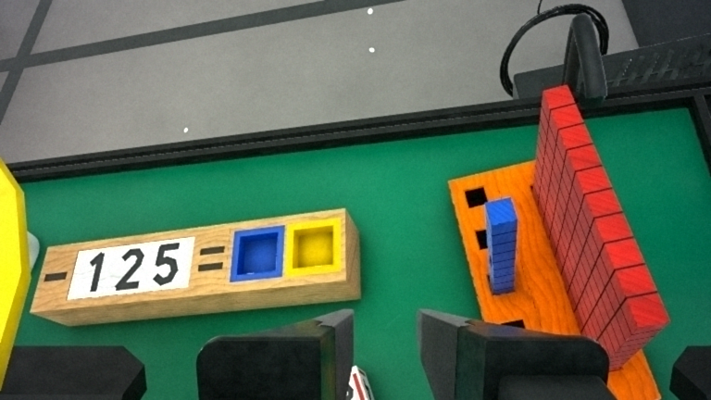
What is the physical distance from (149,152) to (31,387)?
480mm

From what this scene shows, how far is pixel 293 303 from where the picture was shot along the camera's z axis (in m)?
0.433

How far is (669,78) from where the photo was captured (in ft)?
2.566

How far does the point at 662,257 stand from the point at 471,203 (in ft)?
0.473

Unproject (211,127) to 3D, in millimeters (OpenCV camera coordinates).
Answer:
(-460, -232, 1680)

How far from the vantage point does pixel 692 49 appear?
0.798m

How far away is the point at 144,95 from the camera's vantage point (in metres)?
1.823

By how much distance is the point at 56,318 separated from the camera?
46.1cm

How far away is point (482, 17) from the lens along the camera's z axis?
161.5 centimetres

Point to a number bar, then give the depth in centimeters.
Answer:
[150,265], 43.6 centimeters

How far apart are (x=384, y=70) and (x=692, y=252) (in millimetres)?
1313

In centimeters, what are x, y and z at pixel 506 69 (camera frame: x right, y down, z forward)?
(36.5, -31.4, 126.8)

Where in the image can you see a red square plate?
[598, 280]

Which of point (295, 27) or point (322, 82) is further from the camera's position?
point (295, 27)

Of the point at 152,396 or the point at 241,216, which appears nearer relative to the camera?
the point at 152,396

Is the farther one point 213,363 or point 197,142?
point 197,142

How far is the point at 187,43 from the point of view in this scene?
1897 mm

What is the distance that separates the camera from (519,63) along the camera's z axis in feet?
4.930

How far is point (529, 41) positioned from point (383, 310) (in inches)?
52.39

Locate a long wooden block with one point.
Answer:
(293, 243)
